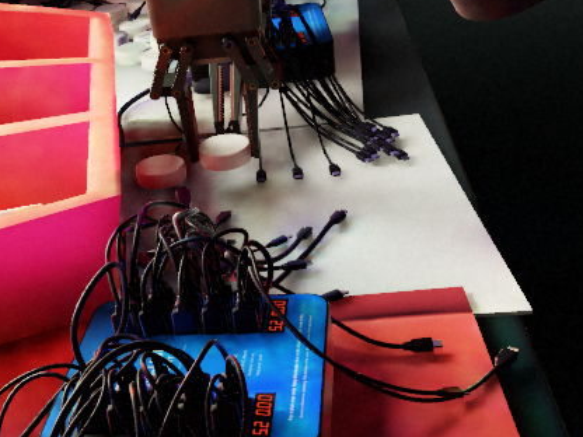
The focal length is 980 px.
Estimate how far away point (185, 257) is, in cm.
64.3
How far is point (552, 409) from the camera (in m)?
0.613
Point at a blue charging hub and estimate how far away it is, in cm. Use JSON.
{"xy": [216, 418], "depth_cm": 54.2}
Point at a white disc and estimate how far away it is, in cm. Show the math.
Location: (230, 154)
Endpoints: (199, 152), (250, 152)
Apparent size = 250 − 199 = 51 px
Physical size ≈ 4.7 cm
Depth = focal length × physical size ÷ apparent size = 980 × 4.7 ÷ 51 = 90.3 cm
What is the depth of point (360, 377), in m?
0.589
